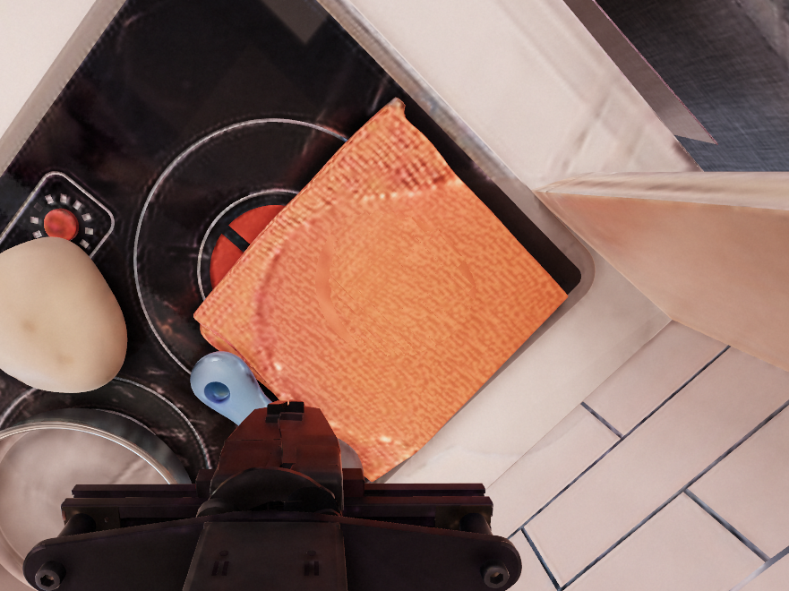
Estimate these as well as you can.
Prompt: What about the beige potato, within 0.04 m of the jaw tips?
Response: No

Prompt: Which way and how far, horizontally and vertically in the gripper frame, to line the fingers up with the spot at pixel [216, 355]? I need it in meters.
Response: left by 0.028, up by 0.012

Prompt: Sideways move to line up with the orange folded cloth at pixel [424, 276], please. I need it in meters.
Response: right by 0.049

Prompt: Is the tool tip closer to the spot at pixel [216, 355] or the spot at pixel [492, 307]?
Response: spot at pixel [216, 355]

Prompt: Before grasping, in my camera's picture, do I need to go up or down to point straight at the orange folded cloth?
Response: up

